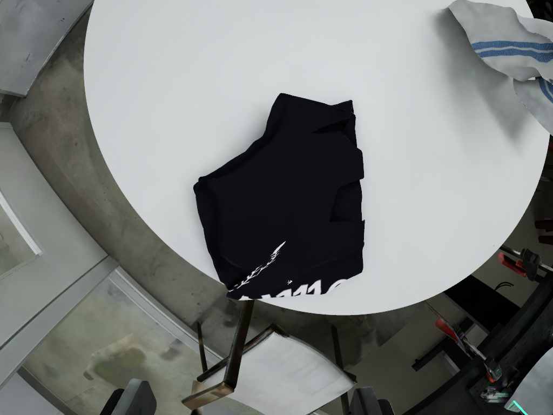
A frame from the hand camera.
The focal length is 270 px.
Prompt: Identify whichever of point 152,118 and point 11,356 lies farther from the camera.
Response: point 11,356

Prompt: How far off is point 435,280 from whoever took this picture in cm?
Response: 39.6 cm

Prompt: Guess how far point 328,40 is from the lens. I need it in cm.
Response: 30.6 cm

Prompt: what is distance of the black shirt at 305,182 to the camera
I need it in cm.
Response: 28.0 cm

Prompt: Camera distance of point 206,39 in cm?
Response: 29.6 cm

